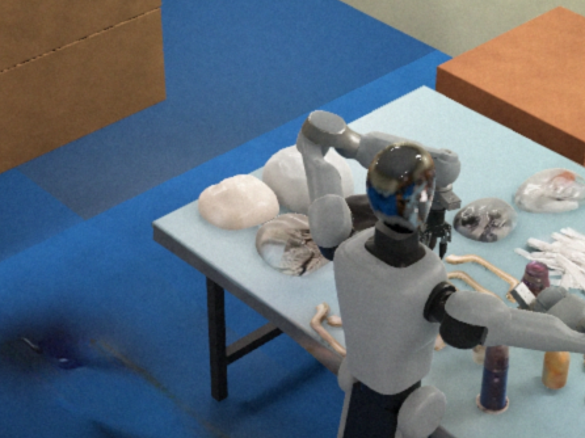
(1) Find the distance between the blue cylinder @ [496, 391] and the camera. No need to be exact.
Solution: 4.0m
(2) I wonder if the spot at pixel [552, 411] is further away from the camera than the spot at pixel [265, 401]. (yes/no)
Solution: no
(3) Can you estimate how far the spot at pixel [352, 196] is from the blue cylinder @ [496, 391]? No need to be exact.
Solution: 1.0m
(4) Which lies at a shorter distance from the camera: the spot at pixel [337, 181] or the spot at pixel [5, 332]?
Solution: the spot at pixel [337, 181]
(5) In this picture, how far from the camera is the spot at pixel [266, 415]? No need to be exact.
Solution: 5.1m
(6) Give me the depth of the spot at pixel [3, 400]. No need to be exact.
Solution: 5.1m
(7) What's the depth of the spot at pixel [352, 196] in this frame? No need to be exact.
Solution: 4.7m
